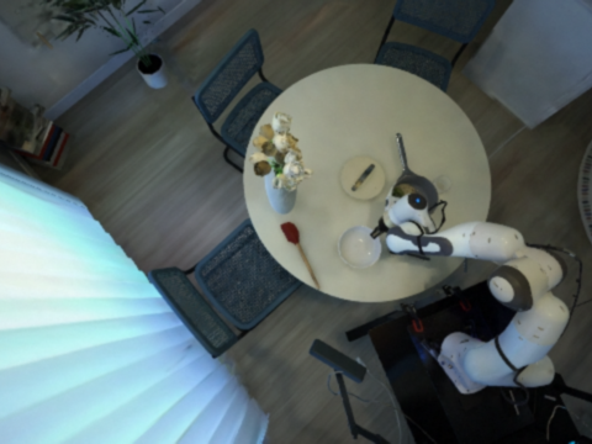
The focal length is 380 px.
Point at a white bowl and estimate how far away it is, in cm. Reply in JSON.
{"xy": [355, 247], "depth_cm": 163.2}
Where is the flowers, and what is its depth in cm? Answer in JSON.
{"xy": [289, 178], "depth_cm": 109.1}
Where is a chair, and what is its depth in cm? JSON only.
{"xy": [463, 36], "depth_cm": 204.4}
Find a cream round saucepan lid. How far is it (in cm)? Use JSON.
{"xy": [368, 185], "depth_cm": 171.5}
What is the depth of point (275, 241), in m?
1.680
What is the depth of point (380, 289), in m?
1.644
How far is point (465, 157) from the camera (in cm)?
176.5
